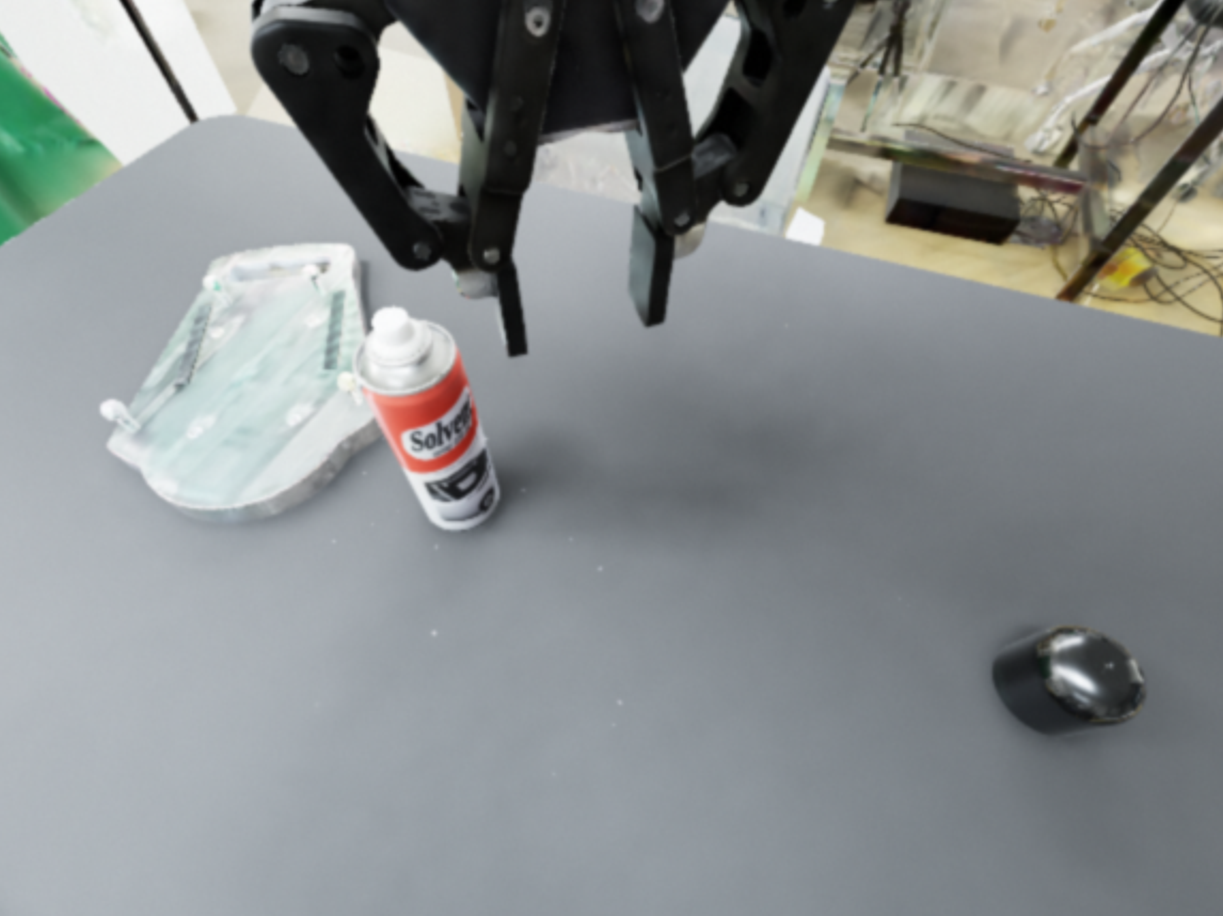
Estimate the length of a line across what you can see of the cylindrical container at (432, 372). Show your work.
Actual size ≈ 5.1 cm
Edges: (386, 439), (471, 397)
Size in the image = √((471 - 386)² + (439 - 397)²) = 95 px
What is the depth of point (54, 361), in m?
0.467
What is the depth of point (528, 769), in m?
0.304
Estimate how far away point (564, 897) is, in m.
0.274
